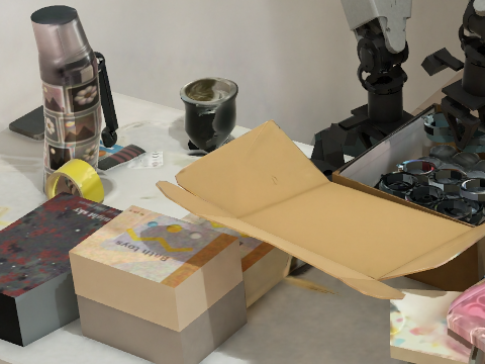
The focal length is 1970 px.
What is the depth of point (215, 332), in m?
2.844
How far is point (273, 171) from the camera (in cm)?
292.8
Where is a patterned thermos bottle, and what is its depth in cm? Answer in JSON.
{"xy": [68, 113], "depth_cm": 315.1}
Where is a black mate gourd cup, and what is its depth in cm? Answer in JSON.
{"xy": [206, 120], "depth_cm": 329.4}
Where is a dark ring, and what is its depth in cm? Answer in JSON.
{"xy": [474, 150], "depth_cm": 301.7}
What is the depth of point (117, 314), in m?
2.835
